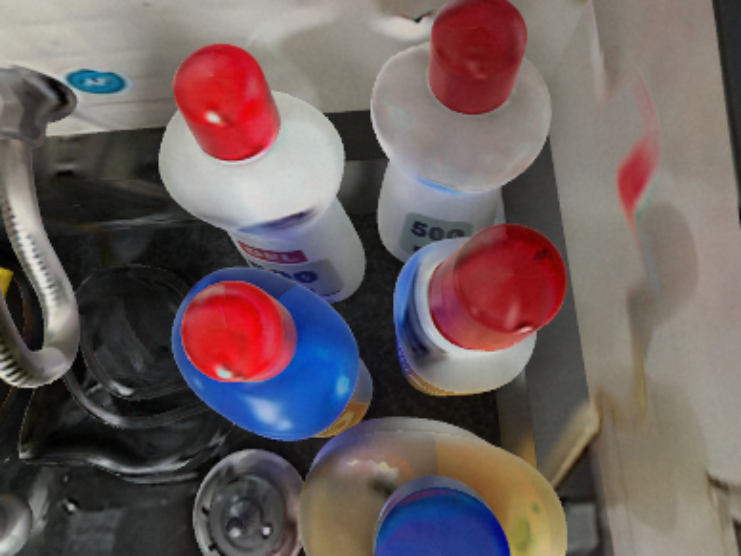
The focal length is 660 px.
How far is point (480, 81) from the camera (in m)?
0.184
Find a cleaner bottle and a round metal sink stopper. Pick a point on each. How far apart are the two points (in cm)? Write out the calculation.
Cleaner bottle: at (484, 320), depth: about 16.1 cm
Round metal sink stopper: at (249, 551), depth: about 35.7 cm
Gap in the image plane: about 18.3 cm
Depth gap = 35.7 - 16.1 = 19.6 cm
Total distance = sqrt(gap in the image plane^2 + depth gap^2) = sqrt(18.3^2 + 19.6^2) = 26.8 cm
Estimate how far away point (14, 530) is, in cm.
38.2
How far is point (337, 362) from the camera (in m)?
0.203
